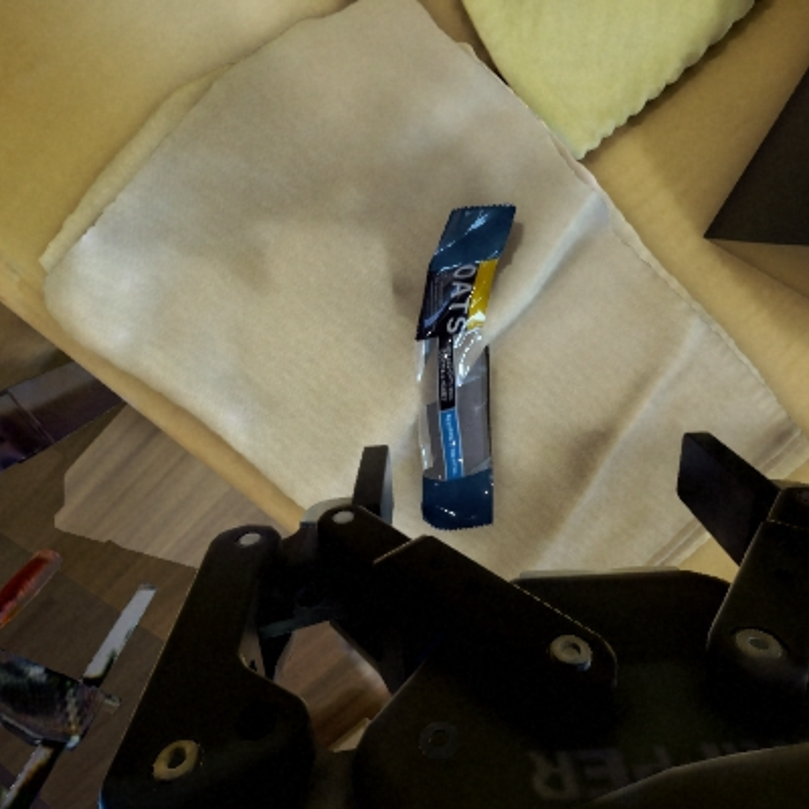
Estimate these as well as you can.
Q: How much distance separates the camera from the spot at <257, 39> (cm)?
A: Somewhere near 22.7 centimetres.
Q: How much distance separates the camera from the snack bar wrapper at pixel <447, 460> (cm)?
A: Somewhere near 26.0 centimetres.
Q: How much distance separates the camera from the spot at <83, 25> (cm)?
A: Somewhere near 22.3 centimetres.
Q: How much distance separates the camera from the spot at <460, 3> (cm)?
A: Somewhere near 22.6 centimetres.
Q: how far left right up down to get on the spot at <460, 3>
Measure in cm.
A: It needs 1.7 centimetres left and 15.6 centimetres up.
Q: The snack bar wrapper at pixel <447, 460> is the target. How far do I shift sideways and vertically to align (cm)?
A: 2.1 centimetres left and 4.2 centimetres down, roughly.
Q: sideways + vertical offset from gripper axis to the spot at <257, 39>
Measure in cm.
A: Slide 10.4 centimetres left and 14.2 centimetres up.
Q: Looking at this frame, should the TCP go left to align with the spot at <83, 25>?
A: yes
